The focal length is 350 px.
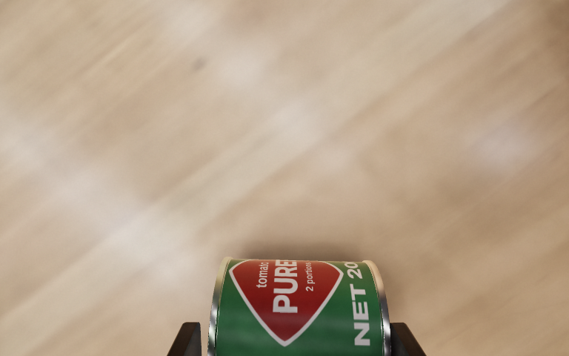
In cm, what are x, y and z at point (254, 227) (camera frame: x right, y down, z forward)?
(-1.7, 2.9, 20.5)

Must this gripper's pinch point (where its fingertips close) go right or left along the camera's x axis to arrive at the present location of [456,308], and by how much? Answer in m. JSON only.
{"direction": "right", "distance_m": 0.098}

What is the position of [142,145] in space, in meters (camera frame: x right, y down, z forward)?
(-0.080, -0.018, 0.199)

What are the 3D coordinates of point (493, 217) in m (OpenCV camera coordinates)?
(0.120, 0.023, 0.203)

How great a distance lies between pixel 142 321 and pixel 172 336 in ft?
0.07

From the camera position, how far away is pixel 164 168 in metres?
0.20

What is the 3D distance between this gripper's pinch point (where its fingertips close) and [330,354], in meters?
0.02

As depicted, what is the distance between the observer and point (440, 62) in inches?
7.55

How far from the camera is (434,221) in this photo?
0.20m

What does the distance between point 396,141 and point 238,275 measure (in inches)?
4.40

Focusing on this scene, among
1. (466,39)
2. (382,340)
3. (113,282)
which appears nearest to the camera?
(382,340)

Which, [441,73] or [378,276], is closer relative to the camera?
[378,276]

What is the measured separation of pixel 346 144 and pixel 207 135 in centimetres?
7.8

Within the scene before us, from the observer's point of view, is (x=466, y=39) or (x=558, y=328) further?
(x=558, y=328)

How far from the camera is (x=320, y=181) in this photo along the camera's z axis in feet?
0.66

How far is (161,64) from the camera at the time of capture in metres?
0.19

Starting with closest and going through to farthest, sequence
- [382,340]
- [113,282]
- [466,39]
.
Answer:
1. [382,340]
2. [466,39]
3. [113,282]

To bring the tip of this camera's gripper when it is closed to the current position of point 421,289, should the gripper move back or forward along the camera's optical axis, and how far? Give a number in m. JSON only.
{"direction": "forward", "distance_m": 0.045}

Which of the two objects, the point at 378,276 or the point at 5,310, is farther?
the point at 5,310

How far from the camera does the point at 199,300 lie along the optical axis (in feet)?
0.69

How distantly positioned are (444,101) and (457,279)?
0.342 ft

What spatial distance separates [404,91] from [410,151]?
1.31 inches

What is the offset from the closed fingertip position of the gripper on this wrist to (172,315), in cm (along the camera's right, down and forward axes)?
(-7.2, 1.4, 4.9)

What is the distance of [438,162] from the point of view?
199mm

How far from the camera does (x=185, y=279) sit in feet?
0.69

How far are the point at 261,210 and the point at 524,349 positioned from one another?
0.18 m

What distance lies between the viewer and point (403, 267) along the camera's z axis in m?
0.21
